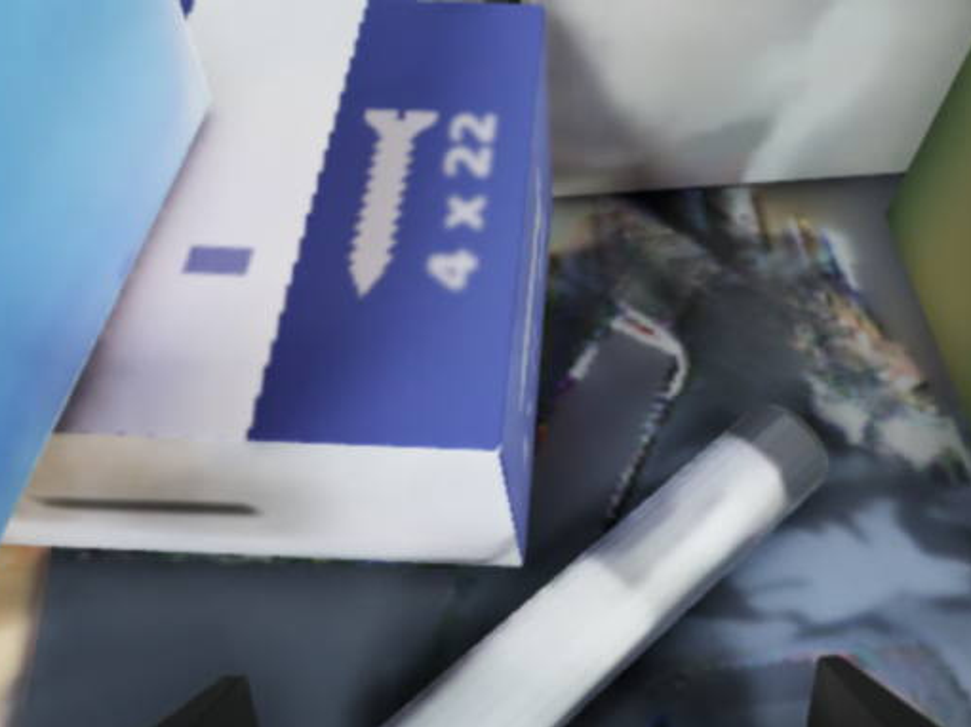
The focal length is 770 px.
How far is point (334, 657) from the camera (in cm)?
12.7
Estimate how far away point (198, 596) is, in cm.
13.1
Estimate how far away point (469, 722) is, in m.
0.106
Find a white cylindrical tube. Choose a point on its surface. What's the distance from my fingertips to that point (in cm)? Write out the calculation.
Where the fingertips would meet: pixel (538, 699), depth ≈ 10.5 cm
White cylindrical tube: pixel (631, 560), depth ≈ 11.7 cm
Ahead = object depth - fingertip depth = 11.7 - 10.5 = 1.2 cm
Right of the fingertips ≈ 1.3 cm
Down from the fingertips ≈ -1.6 cm
Distance = √(ahead² + right² + down²) = √(1.2² + 1.3² + (-1.6)²) = 2.4 cm
